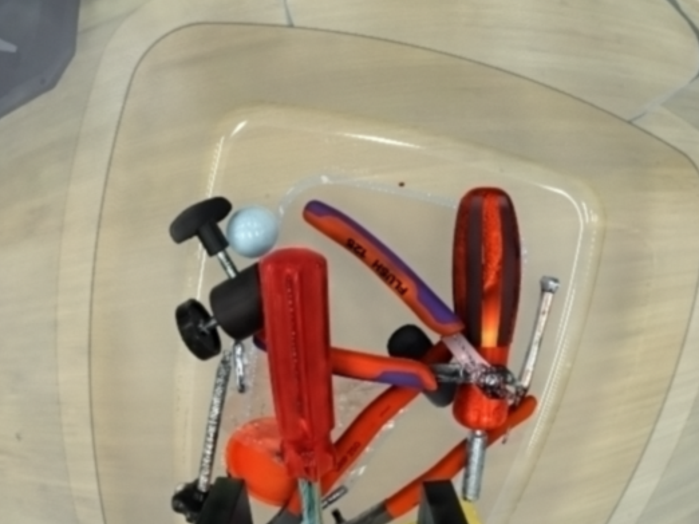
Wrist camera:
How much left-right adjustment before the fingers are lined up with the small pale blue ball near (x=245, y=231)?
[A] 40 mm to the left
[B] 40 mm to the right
[A]
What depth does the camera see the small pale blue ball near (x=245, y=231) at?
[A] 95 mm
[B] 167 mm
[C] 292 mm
[B]
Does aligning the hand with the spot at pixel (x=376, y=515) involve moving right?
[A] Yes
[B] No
[A]
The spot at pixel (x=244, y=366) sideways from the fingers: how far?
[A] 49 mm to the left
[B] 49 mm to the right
[A]
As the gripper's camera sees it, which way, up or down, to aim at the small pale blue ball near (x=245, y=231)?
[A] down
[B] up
[B]
